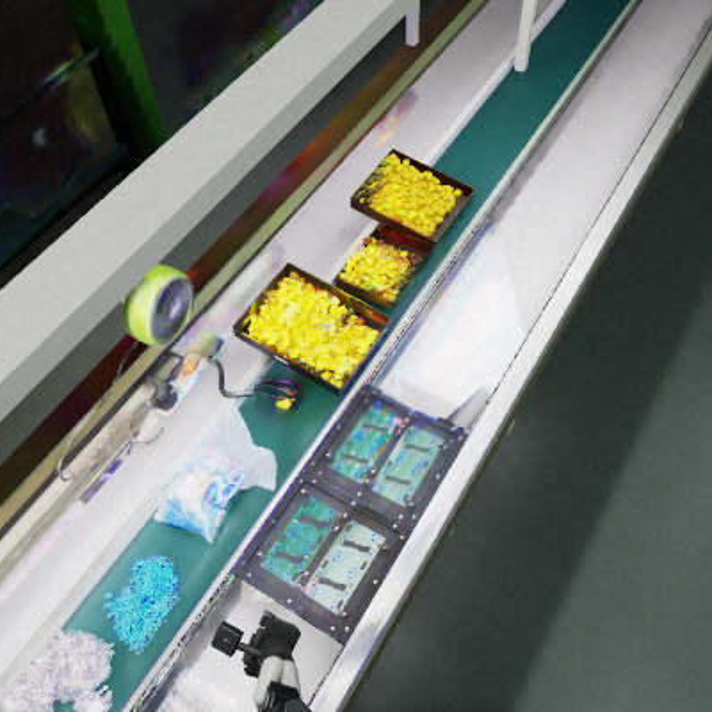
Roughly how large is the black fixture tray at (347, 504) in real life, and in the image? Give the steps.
Actual size ≈ 26.1 cm
Edge pixels: (267, 520), (378, 588)
Apparent size = √((378 − 267)² + (588 − 520)²) = 130 px
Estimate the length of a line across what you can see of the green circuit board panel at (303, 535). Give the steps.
Actual size ≈ 17.7 cm
Edge pixels: (276, 576), (325, 503)
Apparent size = √((325 − 276)² + (576 − 503)²) = 88 px
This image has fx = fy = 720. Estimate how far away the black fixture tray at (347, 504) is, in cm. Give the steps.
Depth = focal length × actual size / apparent size = 720 × 26.1 / 130 = 144.6 cm
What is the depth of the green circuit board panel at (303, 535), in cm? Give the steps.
Depth = focal length × actual size / apparent size = 720 × 17.7 / 88 = 144.8 cm
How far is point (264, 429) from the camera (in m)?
1.598
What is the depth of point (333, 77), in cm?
90.2
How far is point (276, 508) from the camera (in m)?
1.482
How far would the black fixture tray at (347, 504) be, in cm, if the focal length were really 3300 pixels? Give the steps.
Depth = focal length × actual size / apparent size = 3300 × 26.1 / 130 = 662.5 cm
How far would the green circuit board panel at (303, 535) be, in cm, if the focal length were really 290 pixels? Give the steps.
Depth = focal length × actual size / apparent size = 290 × 17.7 / 88 = 58.3 cm
